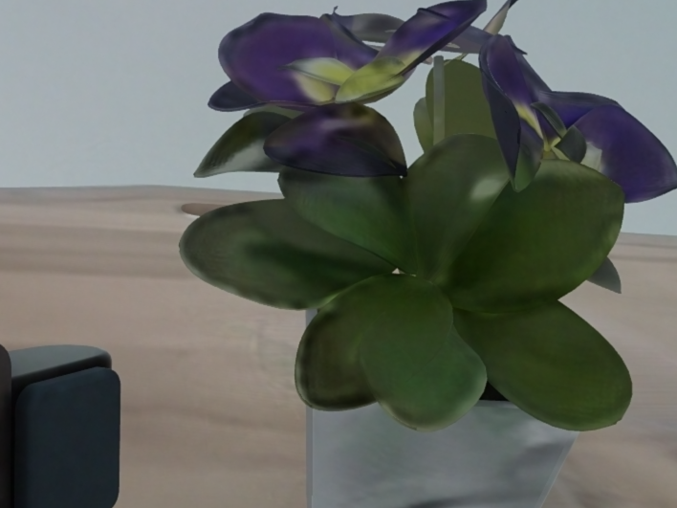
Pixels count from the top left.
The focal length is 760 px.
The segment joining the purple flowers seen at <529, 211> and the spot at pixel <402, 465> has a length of 6.3cm.
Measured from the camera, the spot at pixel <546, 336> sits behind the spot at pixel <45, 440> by 5.2cm.
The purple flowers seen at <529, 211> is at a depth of 14.7cm.
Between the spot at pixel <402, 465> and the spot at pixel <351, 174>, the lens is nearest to the spot at pixel <351, 174>.
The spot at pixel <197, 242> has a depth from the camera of 14.7cm.
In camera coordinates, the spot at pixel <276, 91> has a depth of 15.5cm.
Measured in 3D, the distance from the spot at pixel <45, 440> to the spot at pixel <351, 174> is 7.1cm.
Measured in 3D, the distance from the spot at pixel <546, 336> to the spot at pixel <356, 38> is 8.2cm.
